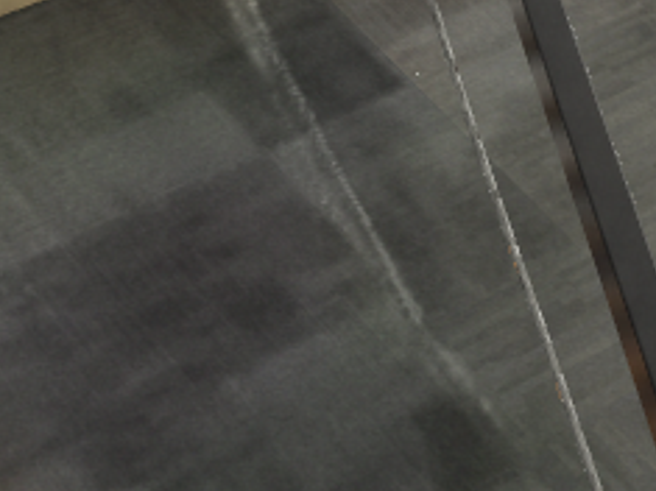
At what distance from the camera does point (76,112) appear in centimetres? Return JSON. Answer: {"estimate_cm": 304}
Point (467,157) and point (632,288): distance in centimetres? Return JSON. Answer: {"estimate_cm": 204}
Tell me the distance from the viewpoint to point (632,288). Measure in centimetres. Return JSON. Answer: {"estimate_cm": 96}
